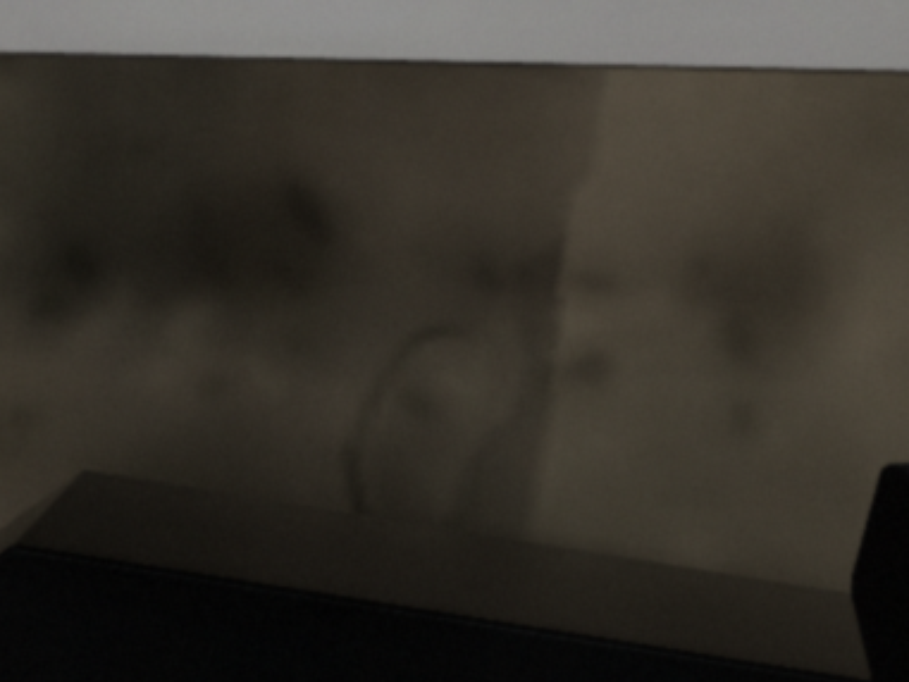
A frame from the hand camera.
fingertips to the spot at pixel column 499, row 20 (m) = 0.05
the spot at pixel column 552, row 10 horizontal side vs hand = right
